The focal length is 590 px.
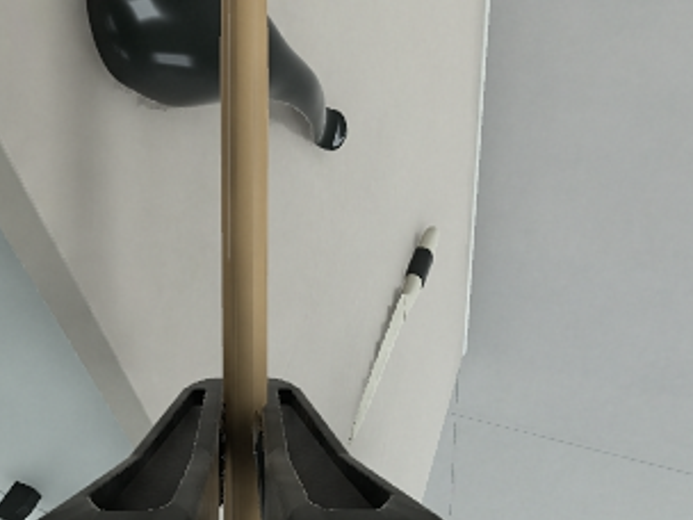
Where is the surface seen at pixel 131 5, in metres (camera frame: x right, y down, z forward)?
(-0.048, -0.056, 0.127)

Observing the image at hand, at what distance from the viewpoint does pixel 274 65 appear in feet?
0.548

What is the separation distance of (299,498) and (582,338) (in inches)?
36.14

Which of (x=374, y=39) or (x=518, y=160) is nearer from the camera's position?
(x=374, y=39)

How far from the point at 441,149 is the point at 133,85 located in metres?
0.435

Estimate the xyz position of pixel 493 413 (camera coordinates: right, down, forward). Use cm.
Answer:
(24.8, 27.3, 109.4)

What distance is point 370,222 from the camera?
37.1cm

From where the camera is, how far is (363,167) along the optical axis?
0.341 meters

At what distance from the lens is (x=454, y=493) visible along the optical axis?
1324 millimetres

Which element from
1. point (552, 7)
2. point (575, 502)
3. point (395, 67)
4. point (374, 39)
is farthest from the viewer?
point (575, 502)

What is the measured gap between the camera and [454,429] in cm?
116.5

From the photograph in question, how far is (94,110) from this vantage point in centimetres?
13.3

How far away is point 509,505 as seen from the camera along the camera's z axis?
127.8 centimetres

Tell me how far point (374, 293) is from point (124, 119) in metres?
0.281

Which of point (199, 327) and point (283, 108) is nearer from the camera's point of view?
point (199, 327)

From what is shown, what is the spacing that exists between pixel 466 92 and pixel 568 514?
94.3 centimetres

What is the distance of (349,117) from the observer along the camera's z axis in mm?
306
